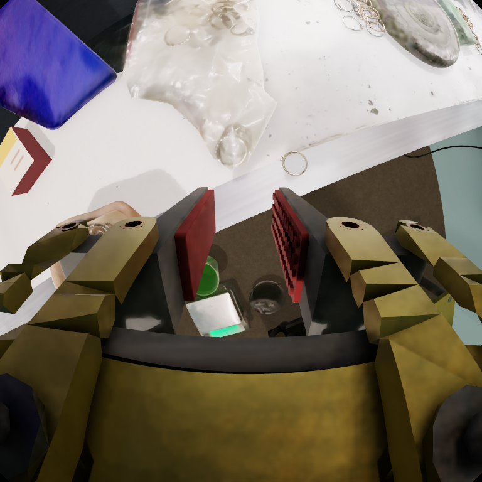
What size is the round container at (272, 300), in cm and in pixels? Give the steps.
True size: about 9.6 cm
Opposite edges: (254, 310), (280, 285)
Size in the image = sqrt((280 - 254)^2 + (310 - 285)^2) = 36 px
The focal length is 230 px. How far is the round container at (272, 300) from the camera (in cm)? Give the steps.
Distance = focal length * true size / size in the image = 230 * 9.6 / 36 = 61.3 cm
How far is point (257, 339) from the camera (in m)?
0.025
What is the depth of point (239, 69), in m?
0.133
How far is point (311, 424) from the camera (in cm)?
1.5
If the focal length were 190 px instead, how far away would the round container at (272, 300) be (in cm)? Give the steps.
Distance = focal length * true size / size in the image = 190 * 9.6 / 36 = 50.7 cm
